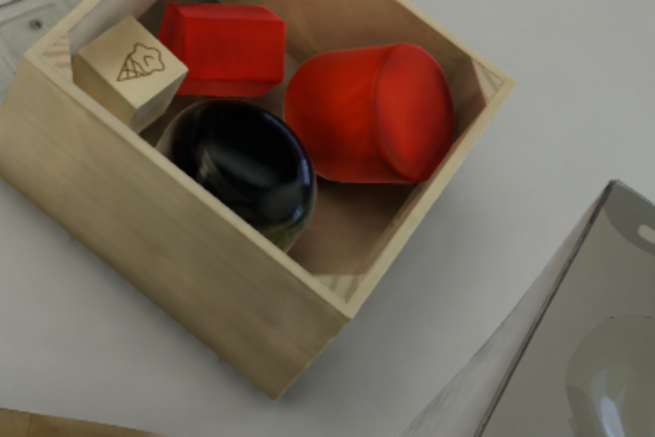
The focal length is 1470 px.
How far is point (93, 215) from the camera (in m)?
0.49
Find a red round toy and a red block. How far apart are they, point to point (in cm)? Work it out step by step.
Red round toy: at (379, 121), depth ≈ 50.2 cm
Red block: at (239, 43), depth ≈ 53.5 cm
Gap across the image ≈ 5.3 cm
Depth gap = 53.5 - 50.2 = 3.3 cm
Distance = √(gap across the image² + depth gap²) = √(5.3² + 3.3²) = 6.2 cm
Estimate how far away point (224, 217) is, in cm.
45.1
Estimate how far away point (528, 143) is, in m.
0.59
